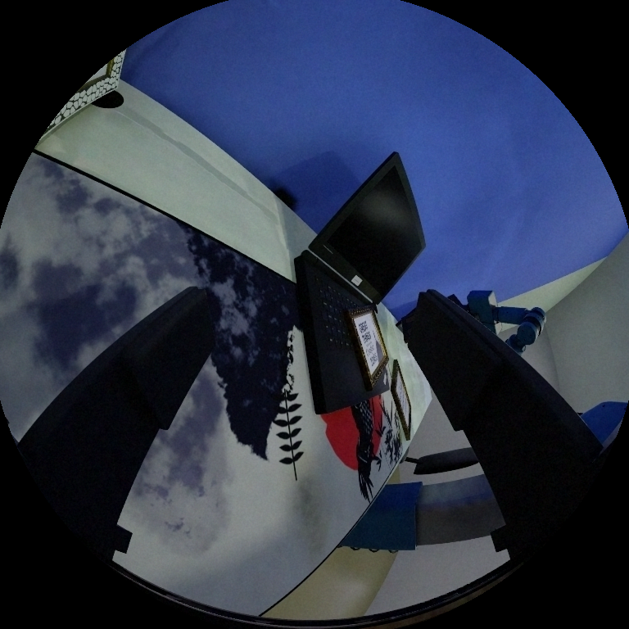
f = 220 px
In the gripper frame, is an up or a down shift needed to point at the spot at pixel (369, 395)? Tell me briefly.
You'd move down.
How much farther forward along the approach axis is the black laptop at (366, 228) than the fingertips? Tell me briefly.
0.332 metres from the fingertips.
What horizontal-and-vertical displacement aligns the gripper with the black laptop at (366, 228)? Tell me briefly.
About 0.096 metres to the right and 0.008 metres up.
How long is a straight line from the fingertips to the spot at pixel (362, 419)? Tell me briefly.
It's 0.378 metres.
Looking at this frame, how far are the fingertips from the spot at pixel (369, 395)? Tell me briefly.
Looks like 0.375 metres.
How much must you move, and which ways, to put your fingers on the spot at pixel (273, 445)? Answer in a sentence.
That's 0.039 metres to the left, 0.163 metres down and 0.049 metres forward.
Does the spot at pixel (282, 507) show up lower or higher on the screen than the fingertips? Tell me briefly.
The spot at pixel (282, 507) is lower in the picture.
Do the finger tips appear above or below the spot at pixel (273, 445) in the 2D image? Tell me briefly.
In the 2D image, the finger tips are above the spot at pixel (273, 445).
